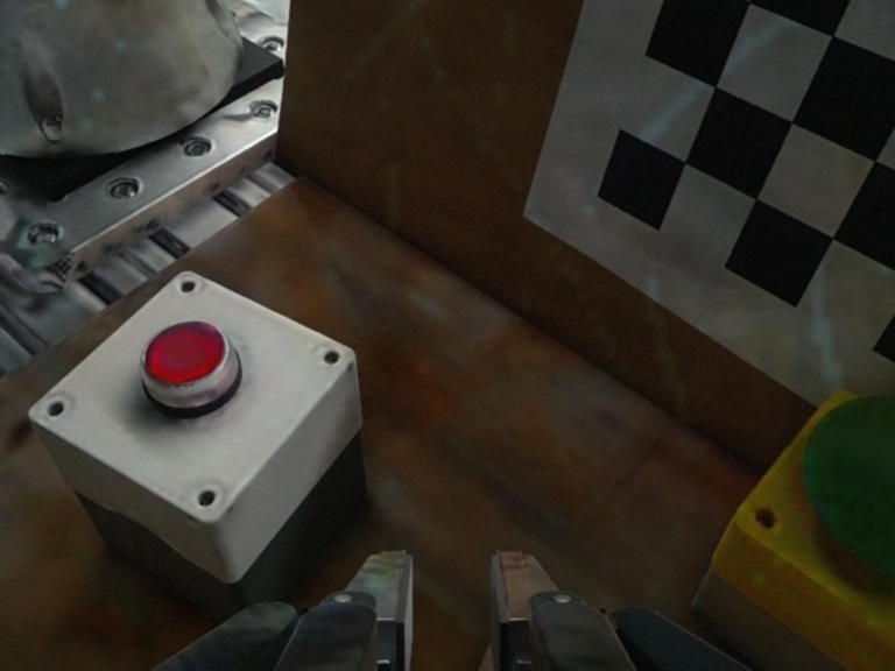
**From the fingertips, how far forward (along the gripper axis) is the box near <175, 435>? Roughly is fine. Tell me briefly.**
Something like 7 cm.

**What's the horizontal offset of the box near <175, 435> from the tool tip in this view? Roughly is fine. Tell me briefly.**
Approximately 8 cm left.

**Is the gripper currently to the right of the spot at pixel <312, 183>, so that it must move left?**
Yes

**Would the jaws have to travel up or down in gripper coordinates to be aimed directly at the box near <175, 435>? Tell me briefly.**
Move the gripper up.

